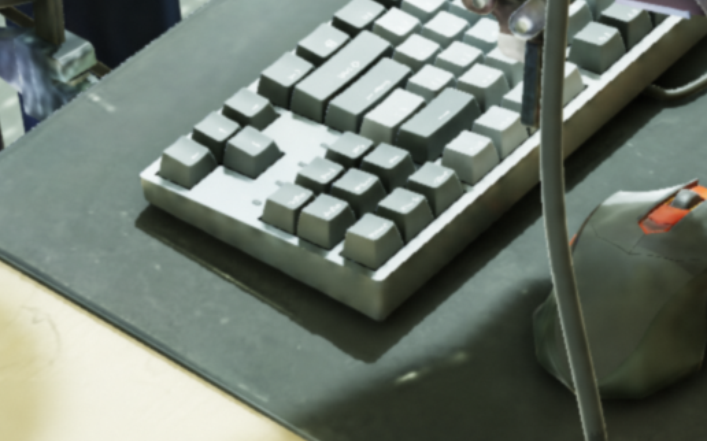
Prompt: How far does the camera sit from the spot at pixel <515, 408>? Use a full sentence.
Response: As far as I can tell, the spot at pixel <515, 408> is 1.39 m from the camera.

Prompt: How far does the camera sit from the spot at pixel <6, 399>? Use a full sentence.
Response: As far as I can tell, the spot at pixel <6, 399> is 1.42 m from the camera.

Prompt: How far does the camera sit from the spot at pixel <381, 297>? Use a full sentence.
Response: As far as I can tell, the spot at pixel <381, 297> is 1.42 m from the camera.

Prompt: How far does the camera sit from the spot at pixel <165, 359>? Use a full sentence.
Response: As far as I can tell, the spot at pixel <165, 359> is 1.43 m from the camera.

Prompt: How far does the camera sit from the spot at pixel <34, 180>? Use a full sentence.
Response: As far as I can tell, the spot at pixel <34, 180> is 1.52 m from the camera.

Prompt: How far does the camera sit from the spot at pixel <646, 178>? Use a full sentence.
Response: As far as I can tell, the spot at pixel <646, 178> is 1.49 m from the camera.

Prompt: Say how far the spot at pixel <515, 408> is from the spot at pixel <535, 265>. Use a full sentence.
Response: The real-world distance between the spot at pixel <515, 408> and the spot at pixel <535, 265> is approximately 0.08 m.

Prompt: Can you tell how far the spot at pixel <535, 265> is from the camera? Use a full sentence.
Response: The distance from the camera to the spot at pixel <535, 265> is 1.45 m.

